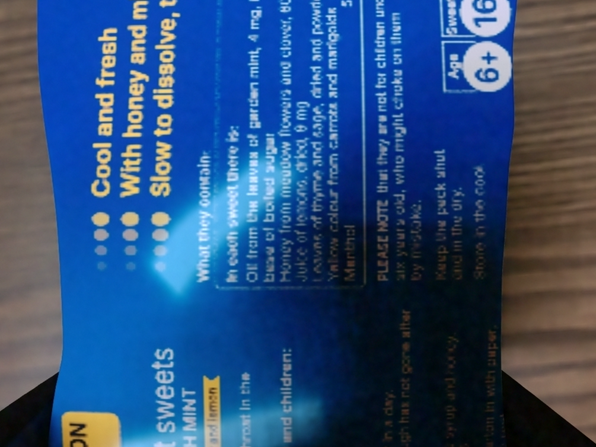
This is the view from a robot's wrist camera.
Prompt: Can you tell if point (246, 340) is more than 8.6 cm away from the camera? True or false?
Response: False.

